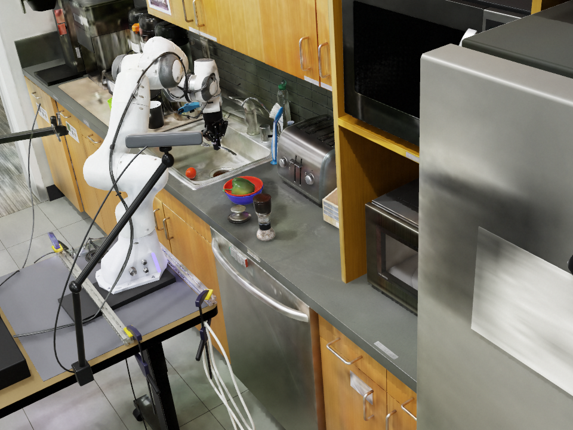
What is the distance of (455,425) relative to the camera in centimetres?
133.6

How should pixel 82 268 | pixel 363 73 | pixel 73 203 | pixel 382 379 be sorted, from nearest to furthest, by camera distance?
pixel 363 73, pixel 382 379, pixel 82 268, pixel 73 203

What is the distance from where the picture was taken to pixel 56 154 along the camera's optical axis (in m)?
4.091

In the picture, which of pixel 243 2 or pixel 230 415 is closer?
pixel 230 415

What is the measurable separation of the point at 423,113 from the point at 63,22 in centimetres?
310.3

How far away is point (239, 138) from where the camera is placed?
3.091 m

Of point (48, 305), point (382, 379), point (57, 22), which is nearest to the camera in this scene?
point (382, 379)

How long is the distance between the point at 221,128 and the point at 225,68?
66.4 cm

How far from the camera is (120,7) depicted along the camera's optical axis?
3497 millimetres

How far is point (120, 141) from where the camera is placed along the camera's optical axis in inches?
80.43

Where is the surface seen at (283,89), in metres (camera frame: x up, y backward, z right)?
(0.506, -2.888, -0.011)

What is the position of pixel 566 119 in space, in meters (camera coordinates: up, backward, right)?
(0.117, -0.877, 0.341)

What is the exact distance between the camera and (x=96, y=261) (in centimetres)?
166.7

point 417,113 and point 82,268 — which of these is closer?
point 417,113

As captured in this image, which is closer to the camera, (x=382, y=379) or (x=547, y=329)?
(x=547, y=329)

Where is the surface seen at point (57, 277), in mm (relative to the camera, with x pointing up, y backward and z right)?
(-197, -2256, -722)

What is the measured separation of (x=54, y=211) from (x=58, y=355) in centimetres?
257.9

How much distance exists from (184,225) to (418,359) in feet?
5.211

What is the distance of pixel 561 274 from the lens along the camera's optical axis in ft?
3.197

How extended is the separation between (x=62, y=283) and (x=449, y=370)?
4.475 ft

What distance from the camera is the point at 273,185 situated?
2.640 meters

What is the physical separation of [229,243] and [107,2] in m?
1.680

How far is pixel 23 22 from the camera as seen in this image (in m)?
3.968
